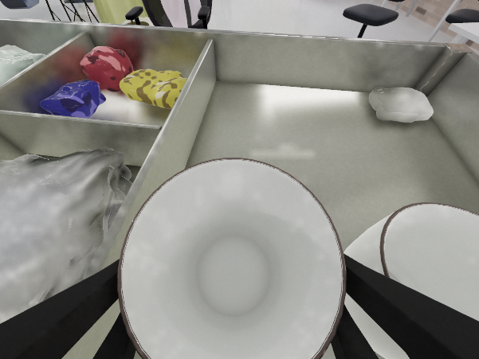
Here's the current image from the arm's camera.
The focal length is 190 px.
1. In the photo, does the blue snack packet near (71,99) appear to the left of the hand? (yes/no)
yes
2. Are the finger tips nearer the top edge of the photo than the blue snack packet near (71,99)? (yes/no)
no
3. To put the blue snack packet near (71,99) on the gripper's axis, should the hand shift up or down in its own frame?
up
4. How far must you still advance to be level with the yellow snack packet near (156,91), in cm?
~20.8 centimeters
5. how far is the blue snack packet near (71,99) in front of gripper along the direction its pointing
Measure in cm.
~17.7 centimeters
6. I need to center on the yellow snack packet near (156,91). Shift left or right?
left
